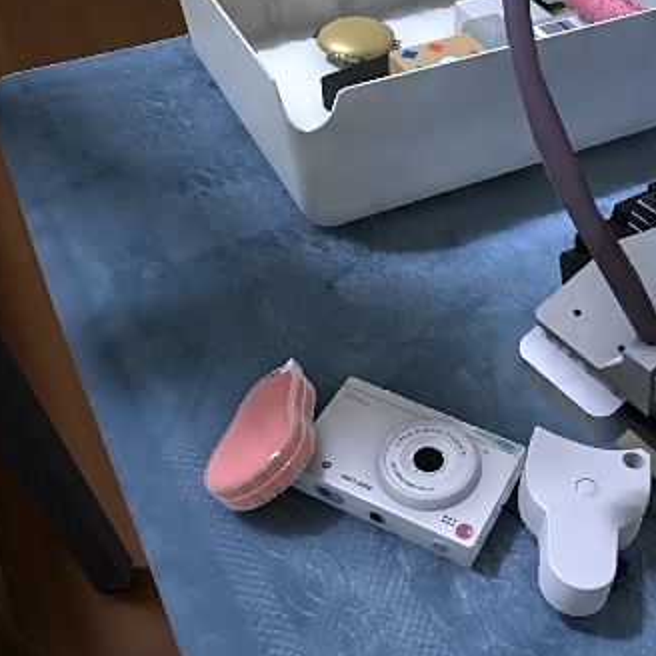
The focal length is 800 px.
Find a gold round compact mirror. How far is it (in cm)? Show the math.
Pixel: (337, 33)
Opposite edges: (320, 45), (393, 31)
Size in pixels = sqrt((393 - 320)^2 + (45 - 31)^2) = 74 px
Actual size ≈ 5.5 cm
Depth = focal length * actual size / size in pixels = 800 * 5.5 / 74 = 59.5 cm
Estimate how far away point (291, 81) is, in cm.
57.2
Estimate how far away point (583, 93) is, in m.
0.481
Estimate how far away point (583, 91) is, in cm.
48.0
